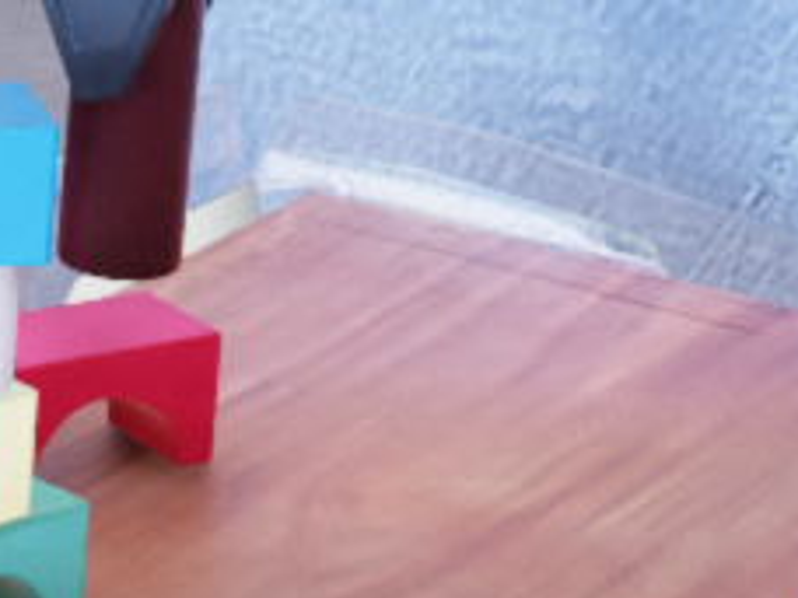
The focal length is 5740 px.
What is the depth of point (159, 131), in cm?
123.8
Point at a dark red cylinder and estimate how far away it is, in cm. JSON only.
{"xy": [145, 180], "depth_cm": 124.2}
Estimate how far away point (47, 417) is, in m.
1.265
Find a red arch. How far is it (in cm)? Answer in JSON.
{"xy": [57, 344], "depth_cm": 127.0}
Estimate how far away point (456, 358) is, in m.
1.366
